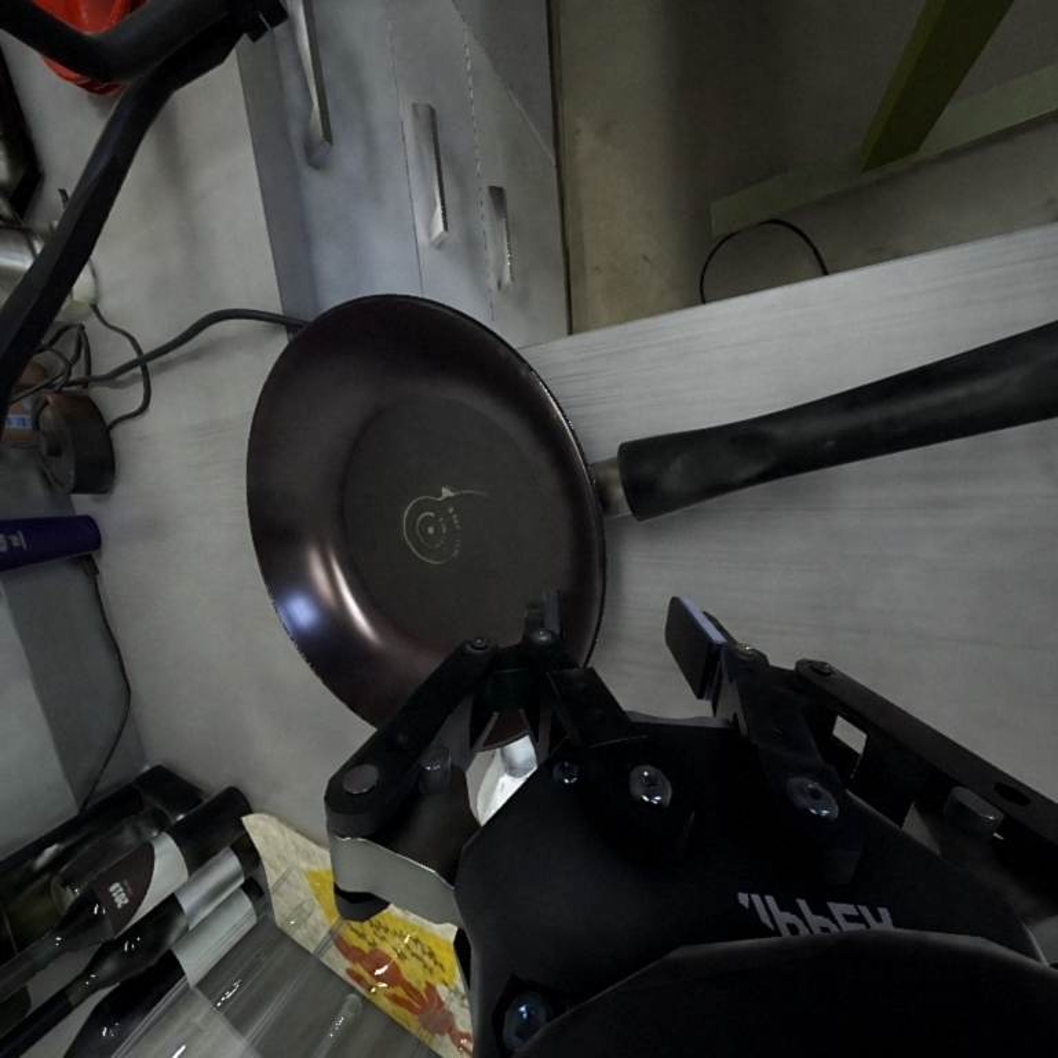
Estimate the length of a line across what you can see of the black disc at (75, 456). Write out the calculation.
Physical size: about 14.5 cm
Opposite edges: (62, 390), (83, 494)
Size in pixels = sqrt((83 - 62)^2 + (494 - 390)^2) = 106 px
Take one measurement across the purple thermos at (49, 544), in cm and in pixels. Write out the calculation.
Physical size: about 7.0 cm
Opposite edges: (48, 516), (51, 561)
Size in pixels = sqrt((51 - 48)^2 + (561 - 516)^2) = 45 px
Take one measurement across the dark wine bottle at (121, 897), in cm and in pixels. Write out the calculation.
Physical size: about 7.1 cm
Opposite edges: (102, 873), (139, 919)
Size in pixels = sqrt((139 - 102)^2 + (919 - 873)^2) = 59 px
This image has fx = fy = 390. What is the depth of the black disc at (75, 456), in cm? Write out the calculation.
Distance = focal length * physical size / size in pixels = 390 * 14.5 / 106 = 53.3 cm
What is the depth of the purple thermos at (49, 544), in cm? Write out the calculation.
Distance = focal length * physical size / size in pixels = 390 * 7.0 / 45 = 60.7 cm
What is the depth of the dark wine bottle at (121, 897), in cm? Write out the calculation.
Distance = focal length * physical size / size in pixels = 390 * 7.1 / 59 = 46.9 cm
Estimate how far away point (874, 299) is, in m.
0.178
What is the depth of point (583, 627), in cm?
23.7
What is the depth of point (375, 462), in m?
0.328
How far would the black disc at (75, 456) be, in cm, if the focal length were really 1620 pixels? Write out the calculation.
Distance = focal length * physical size / size in pixels = 1620 * 14.5 / 106 = 221.6 cm
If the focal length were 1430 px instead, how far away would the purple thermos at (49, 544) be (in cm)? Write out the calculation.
Distance = focal length * physical size / size in pixels = 1430 * 7.0 / 45 = 222.4 cm
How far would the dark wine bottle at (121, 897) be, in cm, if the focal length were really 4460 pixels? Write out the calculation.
Distance = focal length * physical size / size in pixels = 4460 * 7.1 / 59 = 536.7 cm
